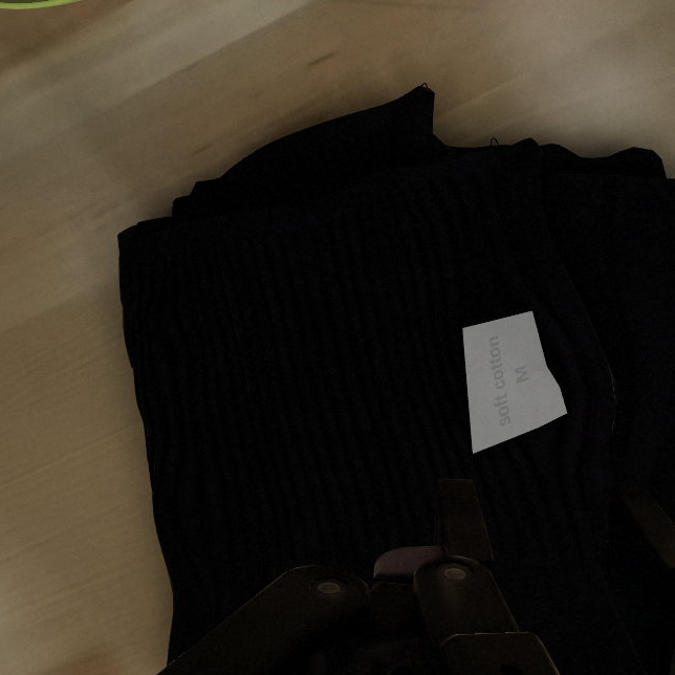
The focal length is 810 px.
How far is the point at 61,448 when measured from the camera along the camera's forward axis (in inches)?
12.68

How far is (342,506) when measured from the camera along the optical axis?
0.911ft

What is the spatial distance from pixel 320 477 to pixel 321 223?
0.088 meters

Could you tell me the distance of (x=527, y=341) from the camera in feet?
0.857

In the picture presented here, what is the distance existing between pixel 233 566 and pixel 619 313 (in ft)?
0.521

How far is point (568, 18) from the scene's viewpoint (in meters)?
0.275

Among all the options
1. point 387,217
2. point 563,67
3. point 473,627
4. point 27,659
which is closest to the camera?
point 473,627

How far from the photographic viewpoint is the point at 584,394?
0.859 feet

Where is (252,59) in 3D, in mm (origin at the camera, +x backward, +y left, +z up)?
(-286, 29, 96)

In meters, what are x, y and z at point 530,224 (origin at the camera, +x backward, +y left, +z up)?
(-0.257, -0.061, 0.036)

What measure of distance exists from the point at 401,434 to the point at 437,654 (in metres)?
0.179

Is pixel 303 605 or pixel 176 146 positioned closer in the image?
pixel 303 605

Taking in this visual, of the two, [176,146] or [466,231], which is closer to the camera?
[466,231]

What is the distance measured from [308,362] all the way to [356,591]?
159mm

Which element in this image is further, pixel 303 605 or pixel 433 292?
pixel 433 292

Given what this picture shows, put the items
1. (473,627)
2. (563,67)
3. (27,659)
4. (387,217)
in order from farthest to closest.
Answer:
(27,659) > (563,67) > (387,217) > (473,627)

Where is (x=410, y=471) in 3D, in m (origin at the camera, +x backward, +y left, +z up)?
(-0.280, -0.025, -0.046)

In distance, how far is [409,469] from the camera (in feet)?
0.917

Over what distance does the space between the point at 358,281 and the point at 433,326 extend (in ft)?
0.112

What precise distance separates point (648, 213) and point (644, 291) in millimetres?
25

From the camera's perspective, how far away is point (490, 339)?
0.257 metres

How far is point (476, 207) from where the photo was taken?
0.864ft

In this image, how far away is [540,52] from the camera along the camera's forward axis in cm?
27.8
